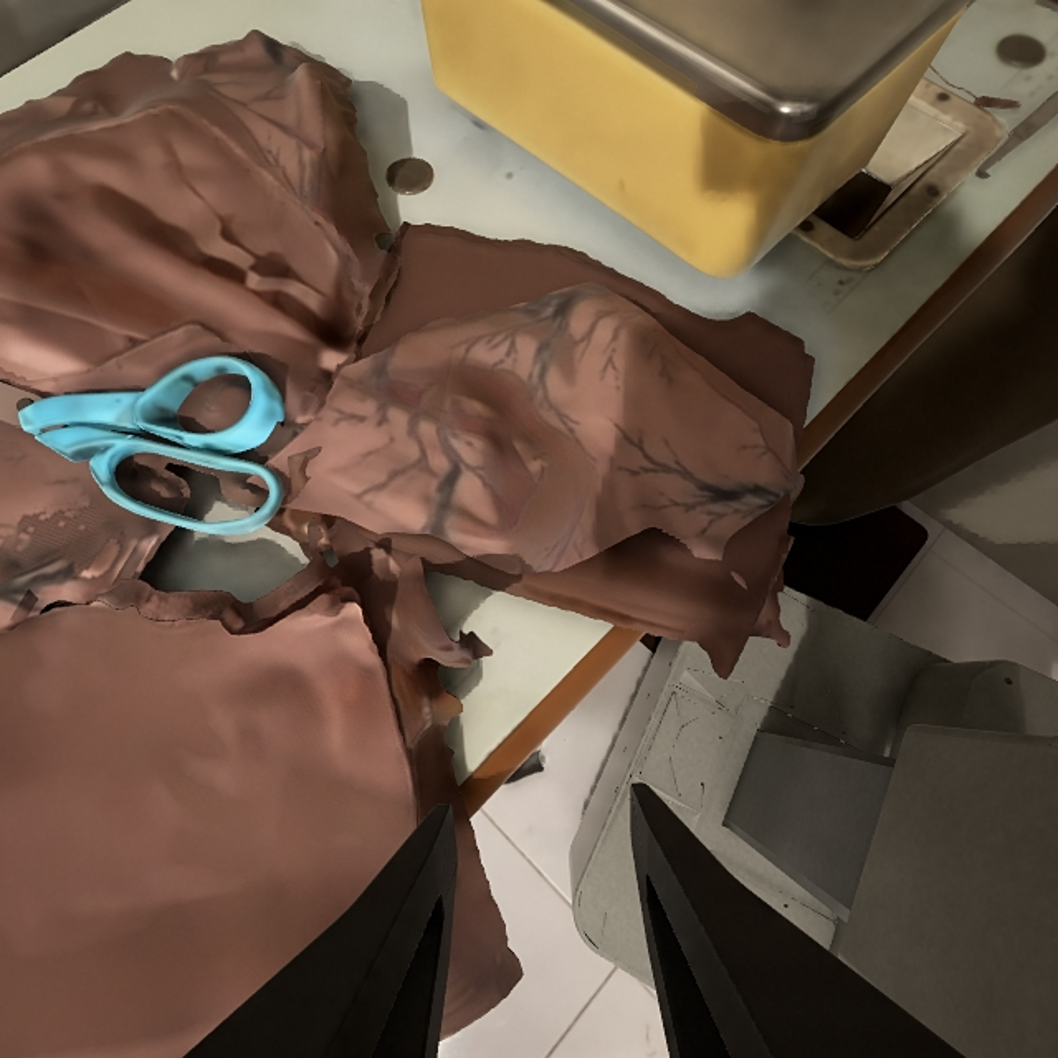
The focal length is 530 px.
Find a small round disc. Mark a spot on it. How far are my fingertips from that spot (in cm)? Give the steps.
Where the fingertips would meet: pixel (542, 818), depth ≈ 10.4 cm
Small round disc: pixel (410, 174), depth ≈ 28.5 cm
Forward = object depth − fingertip depth = 28.5 − 10.4 = 18.1 cm
Right of the fingertips ≈ -6.6 cm
Down from the fingertips ≈ -24.8 cm
Straight-line distance = √(forward² + right² + down²) = √(18.1² + (-6.6)² + (-24.8)²) = 31.4 cm
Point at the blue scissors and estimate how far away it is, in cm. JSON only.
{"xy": [88, 415], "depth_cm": 21.5}
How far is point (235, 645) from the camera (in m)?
0.192
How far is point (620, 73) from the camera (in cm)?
20.0
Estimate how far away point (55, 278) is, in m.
0.223
